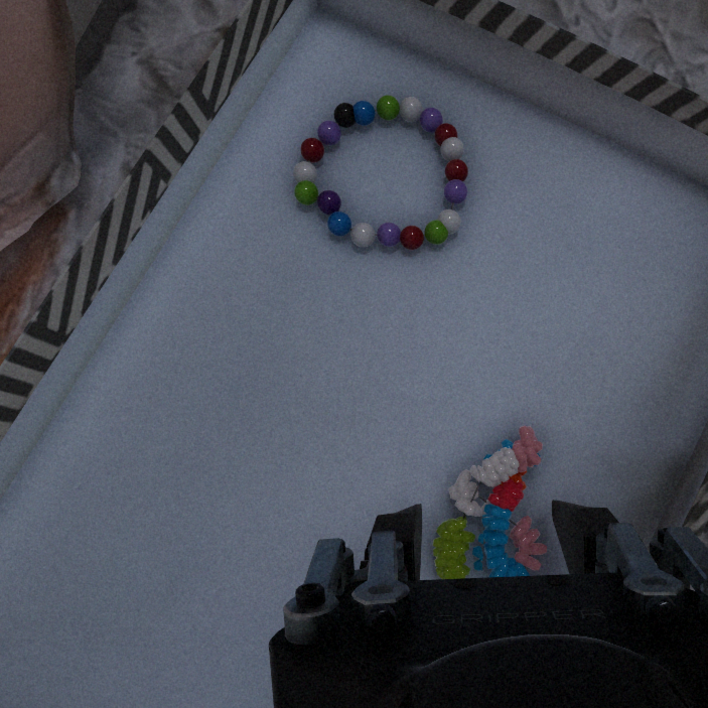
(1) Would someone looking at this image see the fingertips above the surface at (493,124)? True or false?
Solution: False.
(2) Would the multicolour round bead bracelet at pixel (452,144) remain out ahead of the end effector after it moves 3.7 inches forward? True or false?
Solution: False
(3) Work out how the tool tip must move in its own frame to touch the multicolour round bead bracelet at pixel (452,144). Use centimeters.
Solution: Move 1.2 centimeters left, 13.9 centimeters up and 4.3 centimeters forward.
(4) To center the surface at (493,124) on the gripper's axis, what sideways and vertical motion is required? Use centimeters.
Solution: The alignment correction needed for the surface at (493,124) in the gripper's frame is 0.5 centimeters right and 15.0 centimeters up.
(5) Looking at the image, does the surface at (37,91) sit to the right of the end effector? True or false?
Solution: False
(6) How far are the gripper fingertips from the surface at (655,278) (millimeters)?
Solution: I estimate 116 millimeters.
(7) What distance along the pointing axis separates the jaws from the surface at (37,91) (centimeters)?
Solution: 1.4 centimeters ahead.
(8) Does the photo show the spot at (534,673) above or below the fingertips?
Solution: The spot at (534,673) appears below the fingertips in the photo.
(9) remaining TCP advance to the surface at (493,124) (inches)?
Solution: Around 2.2 inches to go.
